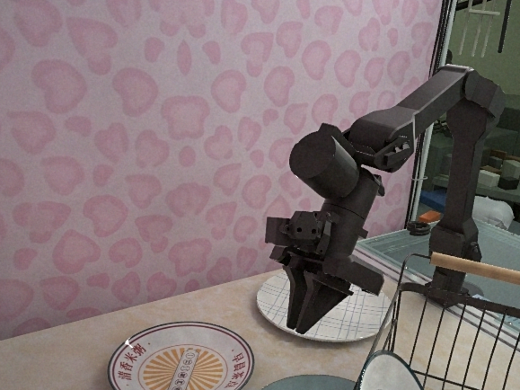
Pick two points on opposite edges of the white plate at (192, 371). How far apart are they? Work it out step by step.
Real size ≈ 19.8 cm
Opposite edges: (107, 375), (254, 359)
Size in the image = √((254 − 107)² + (375 − 359)²) = 148 px
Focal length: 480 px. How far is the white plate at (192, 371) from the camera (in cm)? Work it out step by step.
Distance from the camera = focal length × real size / size in the image = 480 × 19.8 / 148 = 64.2 cm
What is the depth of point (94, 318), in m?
0.790
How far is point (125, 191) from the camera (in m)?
0.807
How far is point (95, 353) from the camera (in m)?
0.711
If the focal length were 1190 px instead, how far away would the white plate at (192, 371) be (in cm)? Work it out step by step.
Distance from the camera = focal length × real size / size in the image = 1190 × 19.8 / 148 = 159.2 cm
